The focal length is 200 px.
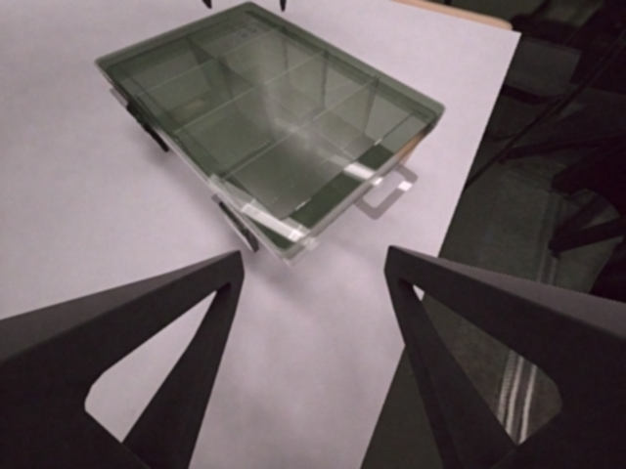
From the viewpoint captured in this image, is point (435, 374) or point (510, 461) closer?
point (510, 461)

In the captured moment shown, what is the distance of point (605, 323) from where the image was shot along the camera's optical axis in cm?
2.5

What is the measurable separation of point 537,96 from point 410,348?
35.19 inches

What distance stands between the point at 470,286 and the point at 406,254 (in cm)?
2.6

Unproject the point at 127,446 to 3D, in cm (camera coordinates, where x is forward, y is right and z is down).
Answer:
(5.0, -4.6, 5.3)

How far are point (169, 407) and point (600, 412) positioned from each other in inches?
3.31

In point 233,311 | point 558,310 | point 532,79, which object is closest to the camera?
point 558,310

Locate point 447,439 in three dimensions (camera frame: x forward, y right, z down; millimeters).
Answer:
(51, 34, 51)

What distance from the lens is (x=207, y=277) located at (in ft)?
0.200

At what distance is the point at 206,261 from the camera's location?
0.215ft

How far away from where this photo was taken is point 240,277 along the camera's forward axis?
86 mm

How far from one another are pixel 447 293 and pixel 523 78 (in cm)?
94.0

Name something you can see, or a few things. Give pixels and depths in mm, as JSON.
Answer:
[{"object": "green organizer box", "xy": [277, 89], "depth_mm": 127}]

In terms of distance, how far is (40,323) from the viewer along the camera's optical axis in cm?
2.9

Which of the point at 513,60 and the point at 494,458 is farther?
the point at 513,60

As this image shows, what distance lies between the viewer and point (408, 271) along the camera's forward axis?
0.067 m

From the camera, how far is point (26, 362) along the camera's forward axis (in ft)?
0.078

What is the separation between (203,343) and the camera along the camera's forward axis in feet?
0.215
